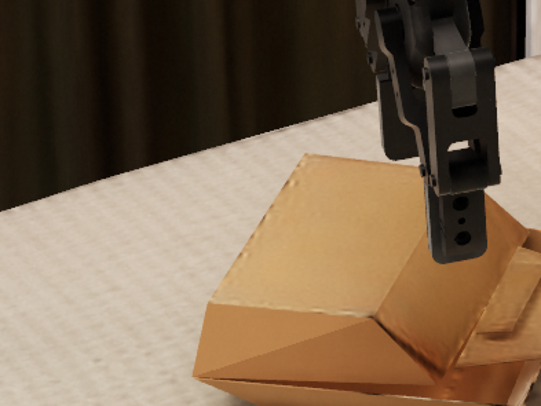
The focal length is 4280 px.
I'm wondering how far the brown cardboard box at x=395, y=342 is from point x=340, y=366. 0.03 metres.
I'm wondering how far point x=32, y=87 is from point x=141, y=381. 0.37 metres.
I'm wondering how far point x=204, y=57 is from point x=395, y=150. 0.57 metres.
I'm wondering how far point x=75, y=22 is from point x=361, y=57. 0.18 metres.
Are the camera and point x=32, y=87 separated by more than 0.9 metres? Yes.
Find the distance between the brown cardboard box at x=395, y=342 and the camera. 1.82 metres.
